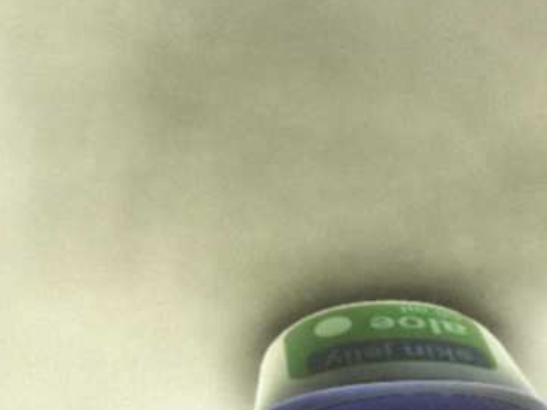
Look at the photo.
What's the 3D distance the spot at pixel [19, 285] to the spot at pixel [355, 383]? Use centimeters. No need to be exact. 7
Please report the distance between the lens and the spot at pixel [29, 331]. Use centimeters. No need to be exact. 23
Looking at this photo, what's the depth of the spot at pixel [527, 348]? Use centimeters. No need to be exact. 24
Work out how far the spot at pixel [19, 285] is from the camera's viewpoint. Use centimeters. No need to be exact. 22
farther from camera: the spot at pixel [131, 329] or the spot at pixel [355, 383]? spot at pixel [131, 329]
